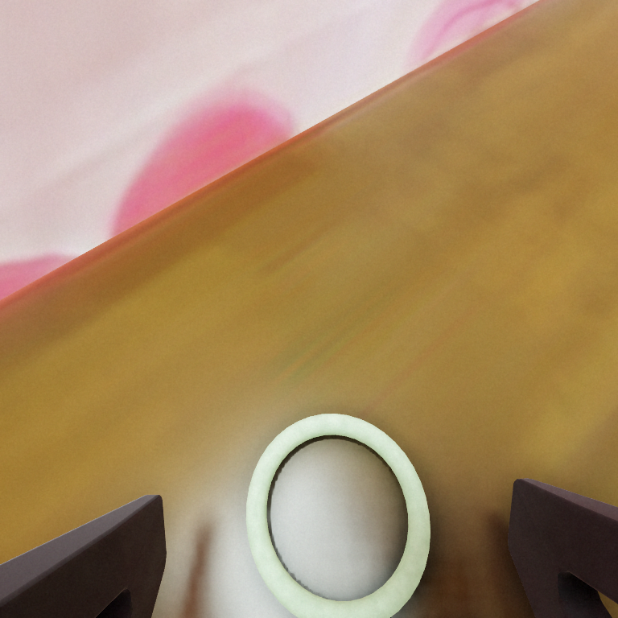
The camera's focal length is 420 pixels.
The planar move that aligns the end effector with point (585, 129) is 10.6 cm right and 9.1 cm up.
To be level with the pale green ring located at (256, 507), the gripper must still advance 1.5 cm.
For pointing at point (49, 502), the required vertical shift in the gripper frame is down.
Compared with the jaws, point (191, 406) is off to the left.
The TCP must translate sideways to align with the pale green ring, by 1.7 cm left.
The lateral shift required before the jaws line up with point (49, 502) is 6.8 cm left.
